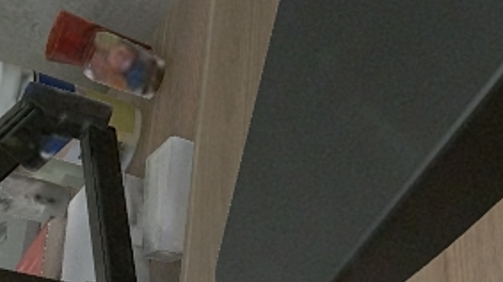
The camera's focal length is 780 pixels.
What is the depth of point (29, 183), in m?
1.34
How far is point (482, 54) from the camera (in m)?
0.04
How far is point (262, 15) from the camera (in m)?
0.78
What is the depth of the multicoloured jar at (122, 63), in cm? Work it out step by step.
Actual span ≈ 10.9 cm
Edge pixels: (85, 51), (163, 77)
Span in the image = √((163 - 85)² + (77 - 51)²) = 82 px
Depth = focal length · actual span / span in the image = 780 · 10.9 / 82 = 103.7 cm
